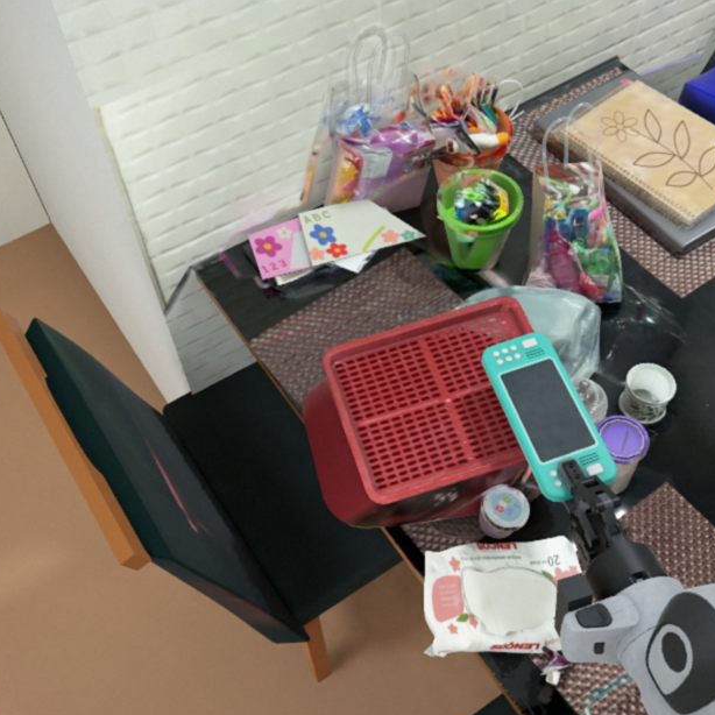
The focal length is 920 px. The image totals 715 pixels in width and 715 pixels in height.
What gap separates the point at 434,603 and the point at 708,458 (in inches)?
16.94

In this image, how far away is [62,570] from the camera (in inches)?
79.74

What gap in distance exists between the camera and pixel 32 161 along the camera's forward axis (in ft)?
7.335

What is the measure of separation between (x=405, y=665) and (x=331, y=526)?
486 millimetres

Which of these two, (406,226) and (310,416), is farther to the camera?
(406,226)

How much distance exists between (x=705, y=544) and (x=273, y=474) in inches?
29.29

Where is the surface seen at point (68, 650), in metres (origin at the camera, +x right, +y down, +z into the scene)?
(-0.605, 0.613, 1.922)

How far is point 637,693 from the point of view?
1.067 meters

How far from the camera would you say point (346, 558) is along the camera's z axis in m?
1.524

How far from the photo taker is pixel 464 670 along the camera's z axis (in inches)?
73.35

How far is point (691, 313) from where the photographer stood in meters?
1.377

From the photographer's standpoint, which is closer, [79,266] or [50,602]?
[50,602]

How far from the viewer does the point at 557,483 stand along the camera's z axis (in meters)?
1.006

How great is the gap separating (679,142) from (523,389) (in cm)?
67.9

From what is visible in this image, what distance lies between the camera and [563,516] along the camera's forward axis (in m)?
1.199

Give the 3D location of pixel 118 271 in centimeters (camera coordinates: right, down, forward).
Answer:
(-47.2, -16.9, 180.9)

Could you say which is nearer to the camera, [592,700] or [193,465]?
[592,700]

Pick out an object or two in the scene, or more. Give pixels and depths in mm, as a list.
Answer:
- red plastic container [409,427]: 1153 mm
- brown placemat [708,257]: 1436 mm
- turquoise game console [542,429]: 1052 mm
